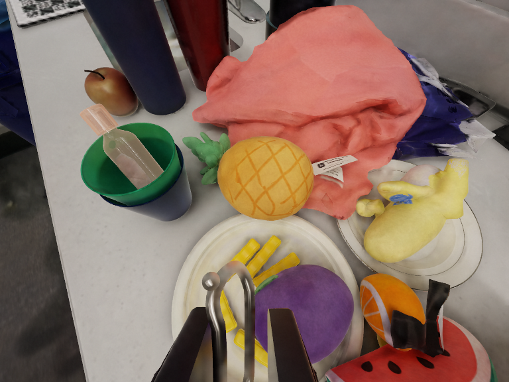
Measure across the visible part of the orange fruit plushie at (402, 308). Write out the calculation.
Physical span ≈ 4.9 cm
Endpoints: (398, 349), (405, 283)
Apparent span = √((405 − 398)² + (349 − 283)²) = 66 px
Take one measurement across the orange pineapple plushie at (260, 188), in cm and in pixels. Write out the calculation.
Physical span ≈ 8.1 cm
Endpoints: (253, 218), (273, 136)
Apparent span = √((273 − 253)² + (218 − 136)²) = 84 px
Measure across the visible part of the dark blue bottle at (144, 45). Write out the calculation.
Physical span ≈ 7.2 cm
Endpoints: (117, 62), (165, 34)
Apparent span = √((165 − 117)² + (62 − 34)²) = 56 px
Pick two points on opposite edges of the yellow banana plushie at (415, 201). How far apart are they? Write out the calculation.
Physical span ≈ 6.9 cm
Endpoints: (403, 176), (433, 239)
Apparent span = √((433 − 403)² + (239 − 176)²) = 70 px
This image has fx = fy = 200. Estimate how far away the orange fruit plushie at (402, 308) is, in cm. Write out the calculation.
Distance = focal length × physical span / apparent span = 200 × 4.9 / 66 = 14.8 cm
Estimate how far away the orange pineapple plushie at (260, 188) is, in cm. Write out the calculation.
Distance = focal length × physical span / apparent span = 200 × 8.1 / 84 = 19.3 cm
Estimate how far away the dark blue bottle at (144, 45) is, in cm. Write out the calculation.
Distance = focal length × physical span / apparent span = 200 × 7.2 / 56 = 25.7 cm
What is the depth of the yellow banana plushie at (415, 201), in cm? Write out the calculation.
Distance = focal length × physical span / apparent span = 200 × 6.9 / 70 = 19.7 cm
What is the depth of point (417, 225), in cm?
19.1
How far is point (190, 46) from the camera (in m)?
0.290
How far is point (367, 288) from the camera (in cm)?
18.1
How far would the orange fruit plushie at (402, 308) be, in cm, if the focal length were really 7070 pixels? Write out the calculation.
Distance = focal length × physical span / apparent span = 7070 × 4.9 / 66 = 524.9 cm
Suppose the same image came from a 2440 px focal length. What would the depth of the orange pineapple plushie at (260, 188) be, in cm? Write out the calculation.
Distance = focal length × physical span / apparent span = 2440 × 8.1 / 84 = 235.3 cm
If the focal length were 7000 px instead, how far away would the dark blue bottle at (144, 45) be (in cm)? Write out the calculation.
Distance = focal length × physical span / apparent span = 7000 × 7.2 / 56 = 900.0 cm
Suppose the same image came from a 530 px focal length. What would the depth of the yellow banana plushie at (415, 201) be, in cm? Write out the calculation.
Distance = focal length × physical span / apparent span = 530 × 6.9 / 70 = 52.2 cm
